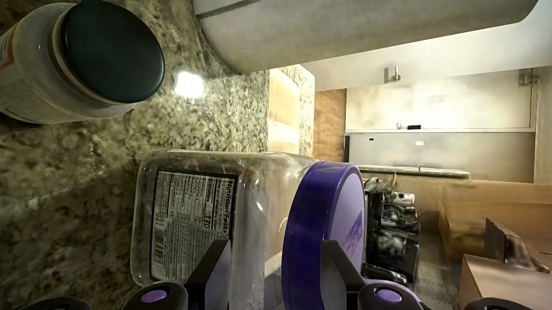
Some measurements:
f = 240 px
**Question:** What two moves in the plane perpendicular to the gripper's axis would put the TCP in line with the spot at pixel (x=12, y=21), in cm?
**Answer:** left: 15.7 centimetres, then up: 12.5 centimetres

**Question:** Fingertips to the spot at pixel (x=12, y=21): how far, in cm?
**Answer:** 20.6 centimetres

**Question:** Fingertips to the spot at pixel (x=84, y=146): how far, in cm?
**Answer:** 17.0 centimetres

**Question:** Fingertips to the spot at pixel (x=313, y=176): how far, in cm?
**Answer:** 6.6 centimetres

